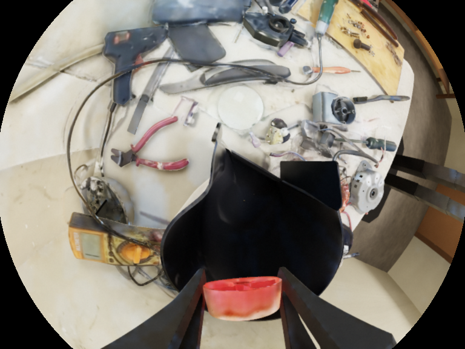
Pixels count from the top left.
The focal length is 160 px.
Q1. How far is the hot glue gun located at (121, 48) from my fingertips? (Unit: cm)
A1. 27.2 centimetres

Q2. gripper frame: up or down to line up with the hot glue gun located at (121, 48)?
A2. up

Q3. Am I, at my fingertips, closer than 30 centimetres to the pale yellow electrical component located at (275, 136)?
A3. yep

